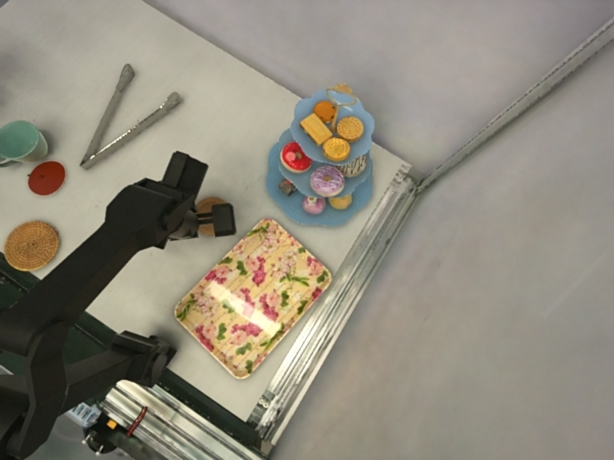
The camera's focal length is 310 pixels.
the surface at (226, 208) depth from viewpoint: 582 millimeters.
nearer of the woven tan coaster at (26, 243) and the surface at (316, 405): The surface at (316, 405).
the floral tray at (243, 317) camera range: 675 millimeters.
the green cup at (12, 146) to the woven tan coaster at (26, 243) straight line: 226 millimeters.
